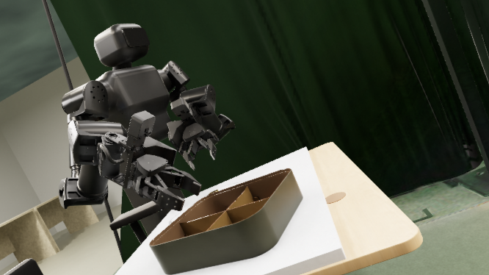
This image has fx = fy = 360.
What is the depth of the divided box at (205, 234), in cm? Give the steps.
Actual size ≈ 29.7 cm
Edge pixels: (153, 252), (300, 202)
Size in pixels = √((300 − 153)² + (252 − 202)²) = 155 px
Distance from the camera = focal length × actual size ÷ size in pixels = 360 × 29.7 ÷ 155 = 69.0 cm
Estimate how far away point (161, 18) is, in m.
2.158
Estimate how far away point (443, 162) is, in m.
1.855
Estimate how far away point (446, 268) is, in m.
1.269
